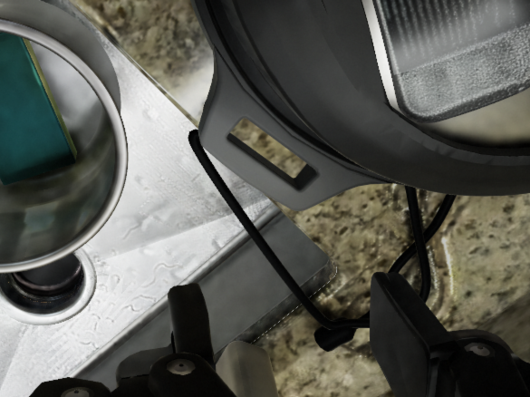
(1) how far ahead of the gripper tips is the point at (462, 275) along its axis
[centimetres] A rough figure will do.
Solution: Roughly 34 centimetres
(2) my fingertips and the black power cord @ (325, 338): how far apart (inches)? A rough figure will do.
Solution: Roughly 15 inches
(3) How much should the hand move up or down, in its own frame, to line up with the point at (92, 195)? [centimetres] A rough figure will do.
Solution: Down by 8 centimetres
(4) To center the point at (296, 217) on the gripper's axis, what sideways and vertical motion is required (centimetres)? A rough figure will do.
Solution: Right by 8 centimetres / down by 9 centimetres
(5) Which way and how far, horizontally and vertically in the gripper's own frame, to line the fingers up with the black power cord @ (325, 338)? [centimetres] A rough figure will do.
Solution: Right by 11 centimetres / down by 19 centimetres
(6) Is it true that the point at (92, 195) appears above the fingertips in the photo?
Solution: Yes
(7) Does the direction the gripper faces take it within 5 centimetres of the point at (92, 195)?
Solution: No
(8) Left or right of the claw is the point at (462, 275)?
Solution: Right
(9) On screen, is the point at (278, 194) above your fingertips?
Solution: Yes
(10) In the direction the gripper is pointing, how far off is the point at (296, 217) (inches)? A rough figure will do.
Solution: Roughly 13 inches
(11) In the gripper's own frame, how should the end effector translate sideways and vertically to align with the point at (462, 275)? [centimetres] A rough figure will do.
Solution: Right by 22 centimetres / down by 14 centimetres
